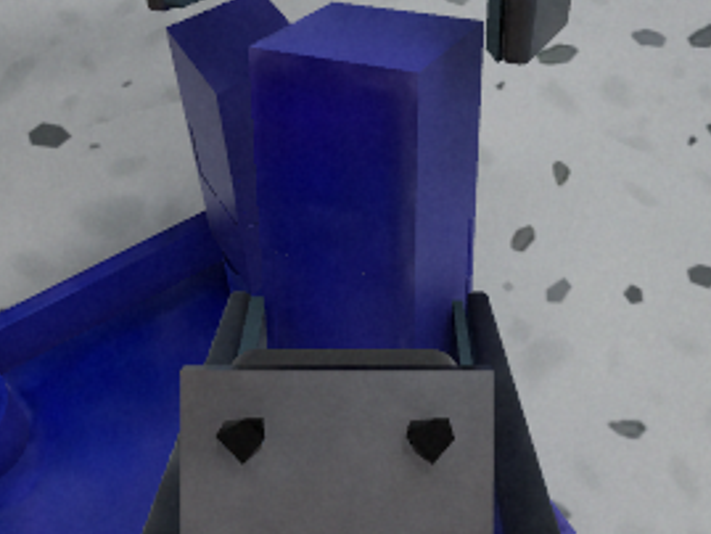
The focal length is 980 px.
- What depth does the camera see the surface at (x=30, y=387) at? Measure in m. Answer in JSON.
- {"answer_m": 0.347}
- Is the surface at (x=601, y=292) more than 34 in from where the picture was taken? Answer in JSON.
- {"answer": false}
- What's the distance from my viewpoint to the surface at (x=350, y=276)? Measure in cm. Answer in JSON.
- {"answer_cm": 16.8}
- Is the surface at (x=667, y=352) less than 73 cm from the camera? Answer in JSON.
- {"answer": true}
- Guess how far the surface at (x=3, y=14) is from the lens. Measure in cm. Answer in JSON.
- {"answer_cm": 45.8}
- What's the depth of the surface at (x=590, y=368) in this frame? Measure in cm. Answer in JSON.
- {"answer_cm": 35.5}
